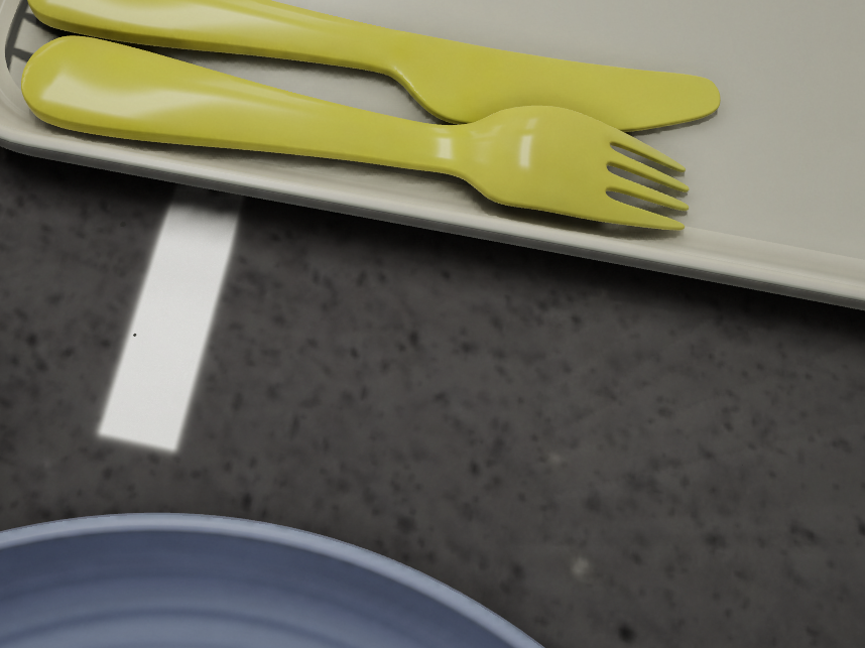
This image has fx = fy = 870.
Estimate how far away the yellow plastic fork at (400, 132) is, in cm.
20.0
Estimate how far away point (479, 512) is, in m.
0.180
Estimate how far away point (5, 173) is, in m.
0.201
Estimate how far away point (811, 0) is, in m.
0.228
